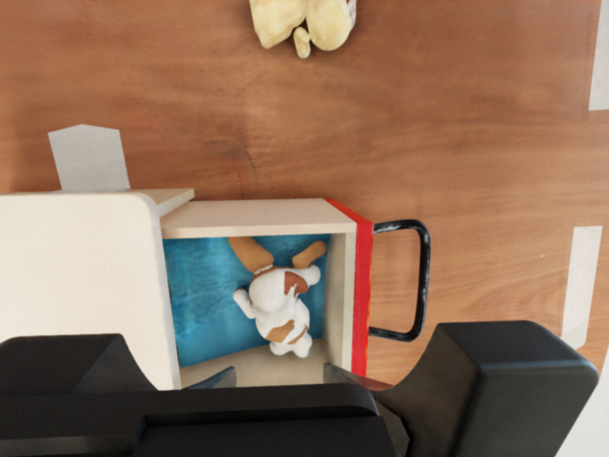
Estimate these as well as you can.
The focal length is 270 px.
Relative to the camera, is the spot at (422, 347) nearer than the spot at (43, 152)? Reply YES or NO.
NO

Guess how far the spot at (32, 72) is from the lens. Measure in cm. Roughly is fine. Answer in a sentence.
As far as I can tell, the spot at (32, 72) is 17 cm from the camera.

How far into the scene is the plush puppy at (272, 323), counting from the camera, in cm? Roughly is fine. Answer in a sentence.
The plush puppy at (272, 323) sits 17 cm from the camera.

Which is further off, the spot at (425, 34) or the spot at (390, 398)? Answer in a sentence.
Between the spot at (425, 34) and the spot at (390, 398), the greater distance from the camera belongs to the spot at (425, 34).

